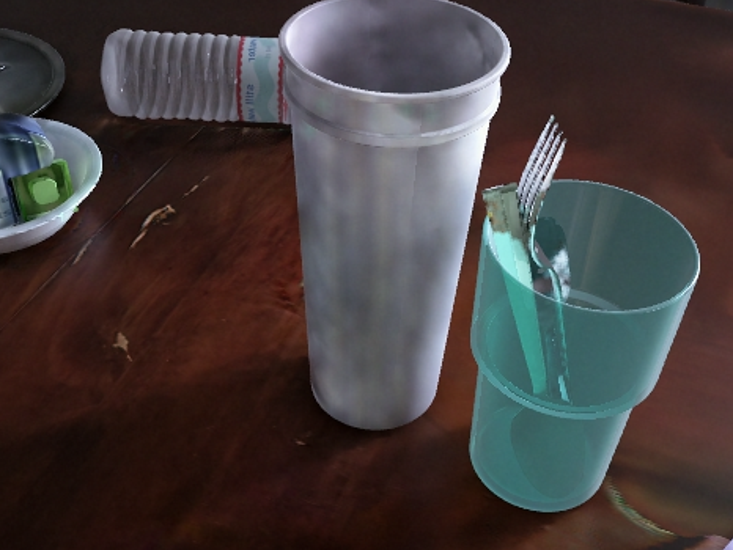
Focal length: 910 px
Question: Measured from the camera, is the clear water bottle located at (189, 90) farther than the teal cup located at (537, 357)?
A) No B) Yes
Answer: B

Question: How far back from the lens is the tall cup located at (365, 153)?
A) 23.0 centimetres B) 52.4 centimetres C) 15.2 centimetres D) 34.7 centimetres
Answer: D

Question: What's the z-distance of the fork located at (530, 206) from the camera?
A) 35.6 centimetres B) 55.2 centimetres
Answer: A

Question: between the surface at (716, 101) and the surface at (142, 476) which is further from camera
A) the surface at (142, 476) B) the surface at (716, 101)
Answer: B

